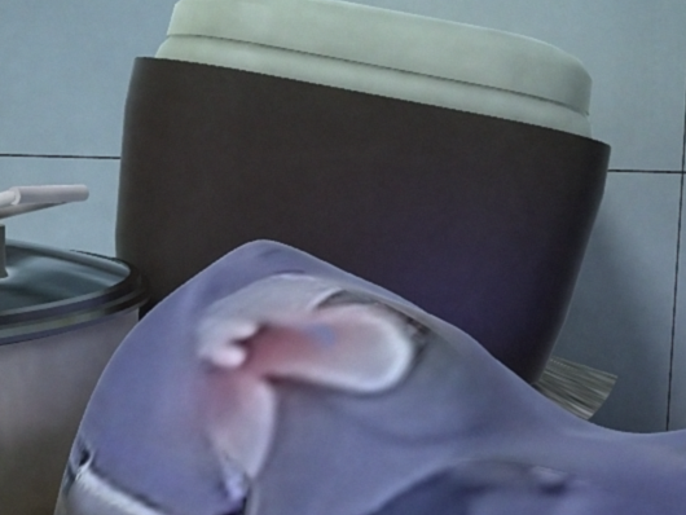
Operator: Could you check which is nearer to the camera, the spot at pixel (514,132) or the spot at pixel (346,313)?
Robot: The spot at pixel (346,313).
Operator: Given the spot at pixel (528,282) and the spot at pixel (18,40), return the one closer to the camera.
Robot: The spot at pixel (528,282).
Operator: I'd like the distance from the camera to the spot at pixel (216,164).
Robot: Around 624 millimetres.
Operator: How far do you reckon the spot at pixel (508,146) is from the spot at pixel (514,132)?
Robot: Around 9 millimetres.
